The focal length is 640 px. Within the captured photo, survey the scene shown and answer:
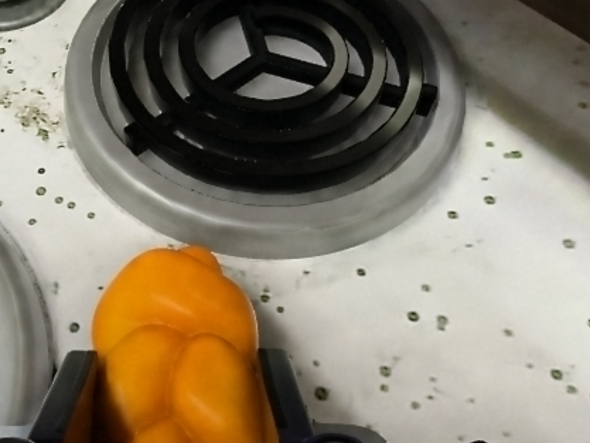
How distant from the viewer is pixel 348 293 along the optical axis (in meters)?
0.187

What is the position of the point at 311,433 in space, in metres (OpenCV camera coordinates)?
(0.002, 0.033, 0.110)

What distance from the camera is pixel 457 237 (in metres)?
0.200

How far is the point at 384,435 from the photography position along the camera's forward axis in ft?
0.563

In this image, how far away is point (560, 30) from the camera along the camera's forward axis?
247mm

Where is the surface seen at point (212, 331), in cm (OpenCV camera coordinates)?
(-1.8, 2.3, 14.1)

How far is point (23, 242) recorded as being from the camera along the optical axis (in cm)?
18.0

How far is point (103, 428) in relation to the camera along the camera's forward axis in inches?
5.04

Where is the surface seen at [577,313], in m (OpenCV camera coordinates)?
(0.075, 0.023, 0.194)

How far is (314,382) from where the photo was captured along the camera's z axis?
0.175m

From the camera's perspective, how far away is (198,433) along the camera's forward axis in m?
0.127

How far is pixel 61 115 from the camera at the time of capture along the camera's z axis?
0.661 ft
